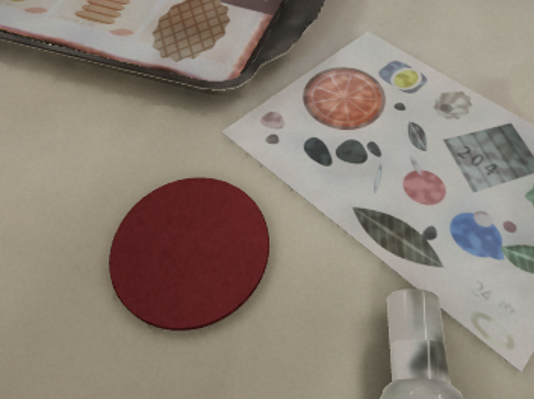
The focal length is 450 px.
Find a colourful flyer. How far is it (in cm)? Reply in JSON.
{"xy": [392, 154], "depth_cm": 29.1}
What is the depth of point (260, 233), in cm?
26.2
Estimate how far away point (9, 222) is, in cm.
27.7
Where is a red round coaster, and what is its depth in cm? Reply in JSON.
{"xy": [191, 263], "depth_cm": 25.3}
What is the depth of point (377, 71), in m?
0.33
